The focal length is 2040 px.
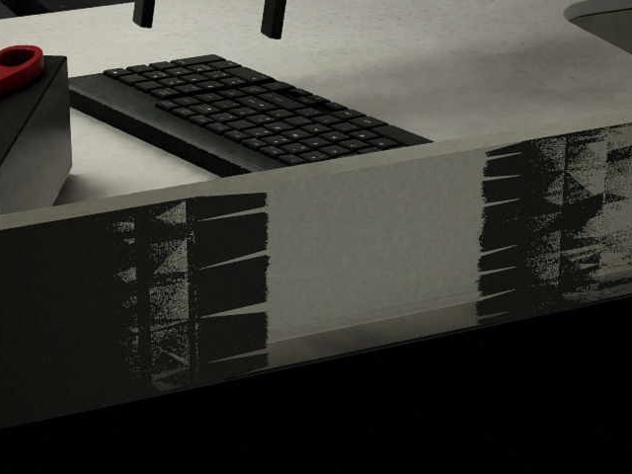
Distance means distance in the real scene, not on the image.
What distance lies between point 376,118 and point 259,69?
0.131 m

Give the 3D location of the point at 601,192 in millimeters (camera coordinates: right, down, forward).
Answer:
(157, -25, 1120)

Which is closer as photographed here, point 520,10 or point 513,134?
point 513,134

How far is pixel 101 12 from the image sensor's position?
1611mm

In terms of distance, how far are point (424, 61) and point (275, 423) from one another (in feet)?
1.395

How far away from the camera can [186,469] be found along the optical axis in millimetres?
1764

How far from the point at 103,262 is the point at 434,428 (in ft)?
3.039

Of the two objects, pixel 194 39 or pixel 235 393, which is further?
pixel 194 39

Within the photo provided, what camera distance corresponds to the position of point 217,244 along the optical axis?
1001 mm

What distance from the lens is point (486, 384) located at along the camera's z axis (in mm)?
1871

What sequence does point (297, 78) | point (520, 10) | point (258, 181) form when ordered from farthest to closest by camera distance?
point (520, 10) → point (297, 78) → point (258, 181)

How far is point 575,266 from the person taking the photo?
1.102 metres

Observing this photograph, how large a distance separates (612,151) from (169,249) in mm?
253

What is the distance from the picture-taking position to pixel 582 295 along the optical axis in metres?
1.111

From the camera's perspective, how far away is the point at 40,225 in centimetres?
95.6

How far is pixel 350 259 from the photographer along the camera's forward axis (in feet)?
3.494

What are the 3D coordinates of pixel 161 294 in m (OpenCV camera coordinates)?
(-0.076, 0.028, 0.998)
